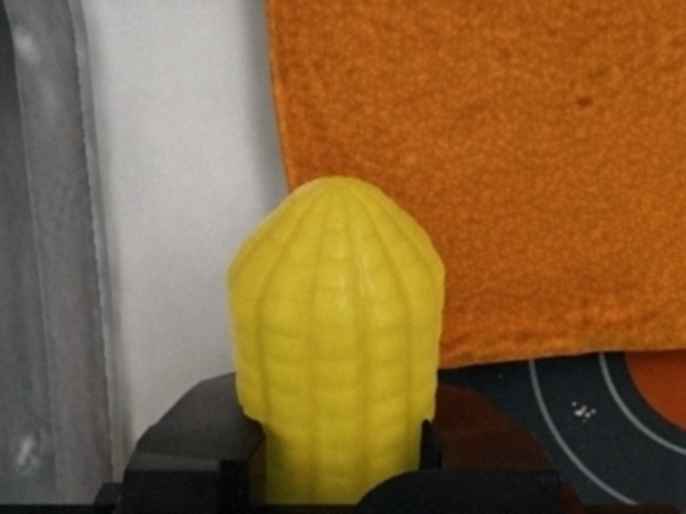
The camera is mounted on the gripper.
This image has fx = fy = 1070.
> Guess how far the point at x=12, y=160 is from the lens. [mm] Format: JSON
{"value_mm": 274}
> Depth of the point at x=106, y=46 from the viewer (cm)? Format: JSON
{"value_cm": 20.4}
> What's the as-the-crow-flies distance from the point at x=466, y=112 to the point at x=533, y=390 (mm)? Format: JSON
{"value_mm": 63}
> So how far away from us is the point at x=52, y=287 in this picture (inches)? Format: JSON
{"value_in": 8.3}
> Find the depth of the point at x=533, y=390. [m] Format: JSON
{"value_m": 0.221}
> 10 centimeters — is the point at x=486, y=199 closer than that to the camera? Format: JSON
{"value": false}
